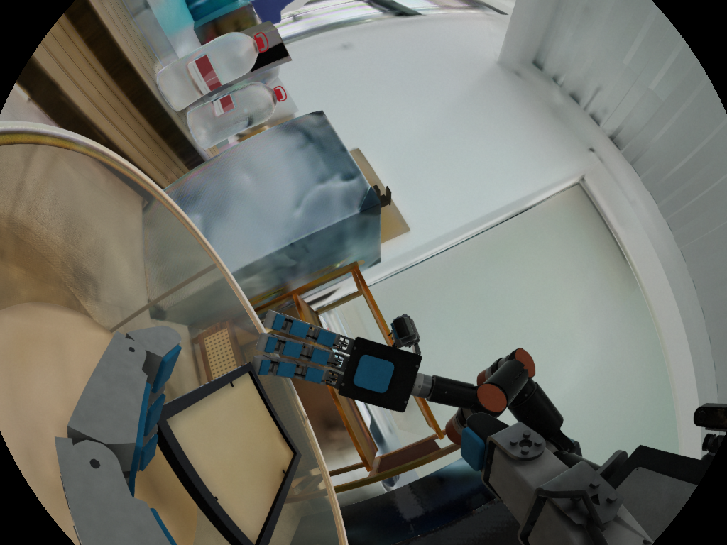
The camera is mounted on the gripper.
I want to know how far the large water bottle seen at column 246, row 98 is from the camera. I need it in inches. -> 43.9 in from the camera.
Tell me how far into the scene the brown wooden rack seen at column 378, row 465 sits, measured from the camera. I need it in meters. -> I'd say 0.740 m.
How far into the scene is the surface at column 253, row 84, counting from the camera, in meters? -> About 1.123 m from the camera.
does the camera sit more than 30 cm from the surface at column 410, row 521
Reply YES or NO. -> YES
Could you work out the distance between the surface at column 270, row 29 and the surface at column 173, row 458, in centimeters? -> It's about 191.5 cm.
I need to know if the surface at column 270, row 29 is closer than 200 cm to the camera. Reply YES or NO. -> YES
